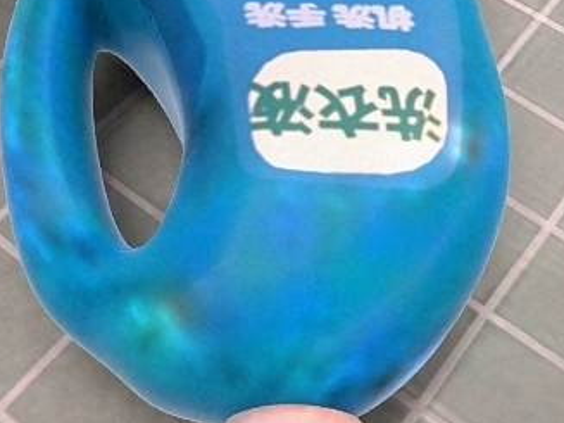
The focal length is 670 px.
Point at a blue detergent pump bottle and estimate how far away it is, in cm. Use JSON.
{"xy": [292, 175], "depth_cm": 14.3}
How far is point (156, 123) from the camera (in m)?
0.233
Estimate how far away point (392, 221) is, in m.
0.141
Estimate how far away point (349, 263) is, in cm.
13.9
